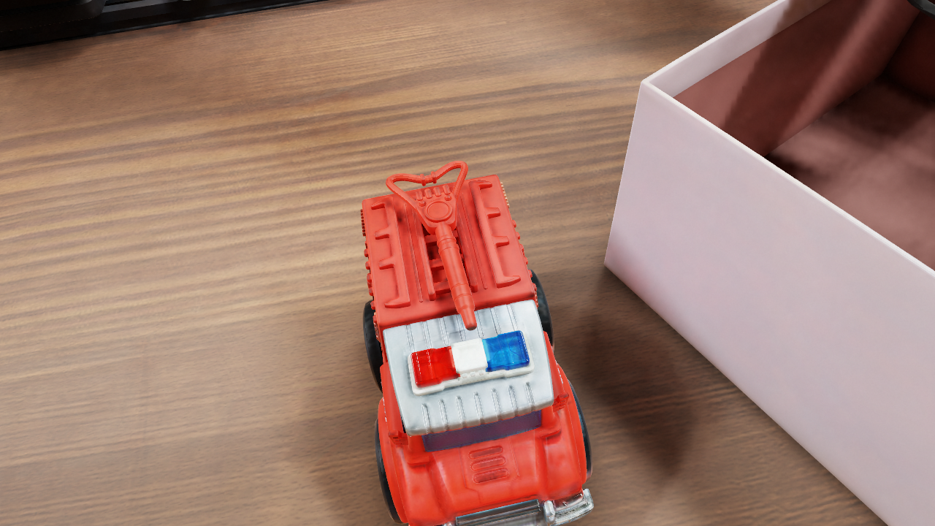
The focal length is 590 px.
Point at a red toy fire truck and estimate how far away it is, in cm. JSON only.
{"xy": [489, 388], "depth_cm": 14.2}
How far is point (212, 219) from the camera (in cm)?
26.8
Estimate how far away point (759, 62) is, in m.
0.20
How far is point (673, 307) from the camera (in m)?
0.21
